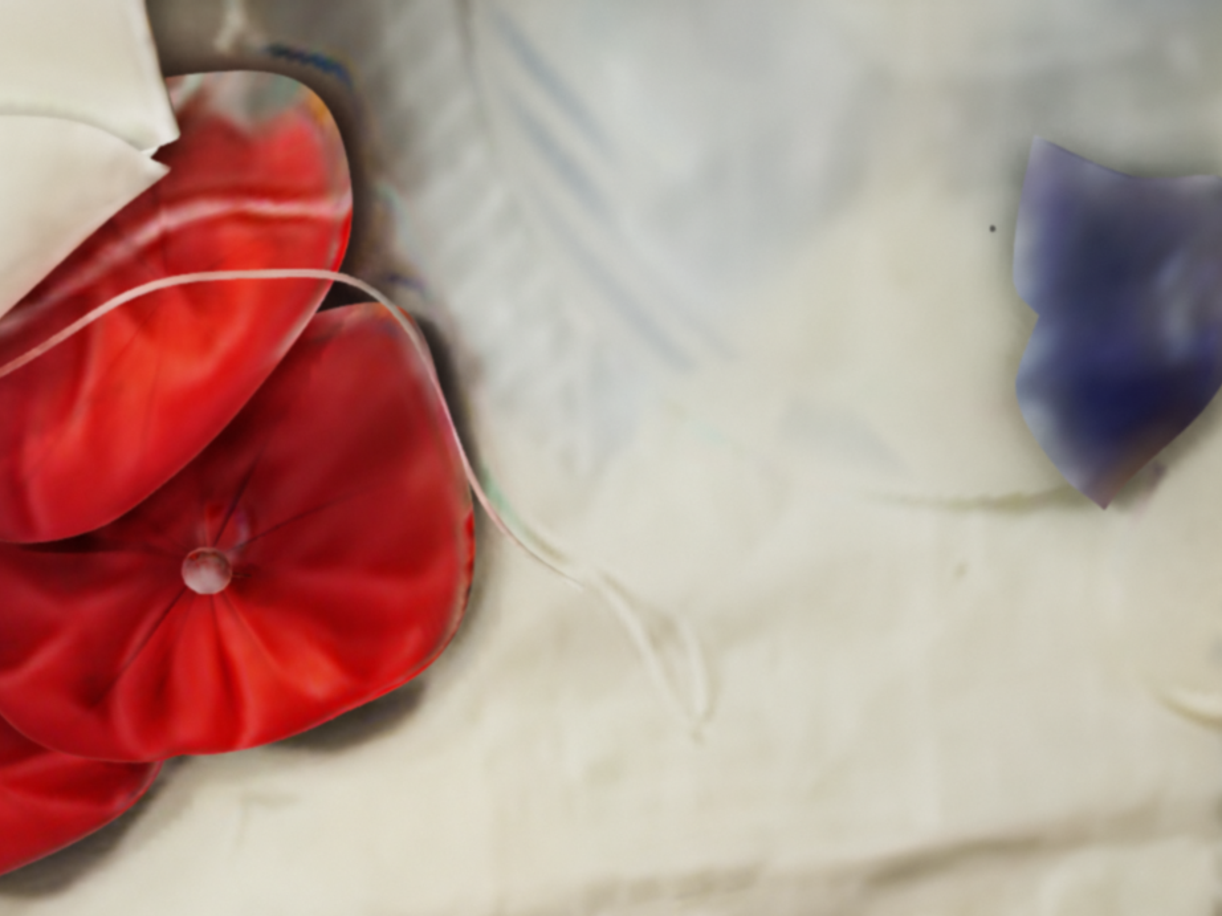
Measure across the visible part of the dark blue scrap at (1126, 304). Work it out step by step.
Actual size: about 4.2 cm
Endpoints: (1084, 495), (1155, 177)
Apparent size = sqrt((1155 - 1084)^2 + (495 - 177)^2) = 326 px
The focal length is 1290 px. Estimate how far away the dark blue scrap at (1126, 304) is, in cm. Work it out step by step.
Depth = focal length * actual size / apparent size = 1290 * 4.2 / 326 = 16.6 cm
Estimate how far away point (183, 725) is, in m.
0.173
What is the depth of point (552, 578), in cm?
18.2
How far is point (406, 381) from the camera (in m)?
0.171
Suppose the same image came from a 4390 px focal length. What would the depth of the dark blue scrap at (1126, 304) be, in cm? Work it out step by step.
Depth = focal length * actual size / apparent size = 4390 * 4.2 / 326 = 56.6 cm
